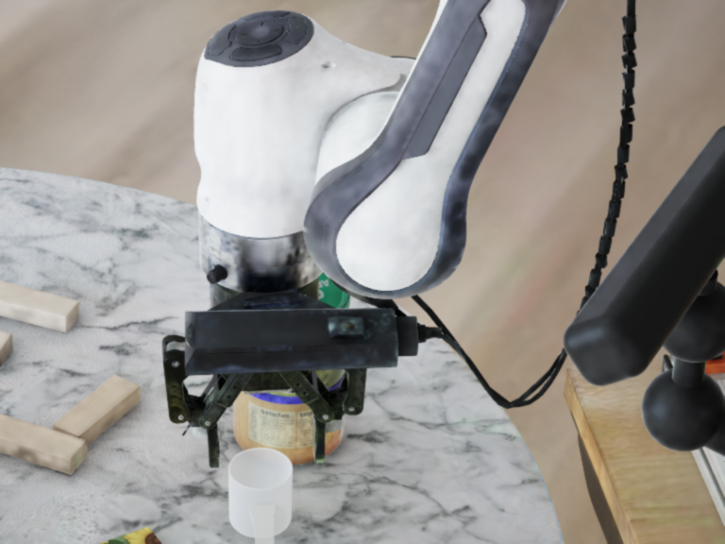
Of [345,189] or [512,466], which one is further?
[512,466]

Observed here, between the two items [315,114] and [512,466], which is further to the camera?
[512,466]

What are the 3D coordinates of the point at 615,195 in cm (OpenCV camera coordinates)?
(15.6, -4.7, 155.7)

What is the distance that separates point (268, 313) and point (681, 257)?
0.619 meters

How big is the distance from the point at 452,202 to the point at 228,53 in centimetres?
17.8

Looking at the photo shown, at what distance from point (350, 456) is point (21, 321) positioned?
12.10 inches

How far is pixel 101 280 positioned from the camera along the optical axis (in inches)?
81.20

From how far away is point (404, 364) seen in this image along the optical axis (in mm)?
1983

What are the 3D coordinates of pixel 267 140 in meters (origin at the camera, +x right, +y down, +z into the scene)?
(-0.060, -0.083, 1.589)

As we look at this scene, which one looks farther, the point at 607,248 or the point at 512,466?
the point at 512,466

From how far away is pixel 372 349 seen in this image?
162.6cm

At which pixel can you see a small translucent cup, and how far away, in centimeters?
(254, 498), 178.5 centimeters

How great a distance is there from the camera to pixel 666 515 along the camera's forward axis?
6.184 feet

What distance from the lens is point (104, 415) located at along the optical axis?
1896mm

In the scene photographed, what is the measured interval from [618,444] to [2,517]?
47.7 centimetres

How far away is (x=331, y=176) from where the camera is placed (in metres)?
1.535

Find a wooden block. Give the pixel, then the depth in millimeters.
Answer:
[62, 450], 1860 millimeters

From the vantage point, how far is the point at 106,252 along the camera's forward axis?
2.094 meters

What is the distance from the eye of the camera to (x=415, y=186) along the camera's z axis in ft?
4.955
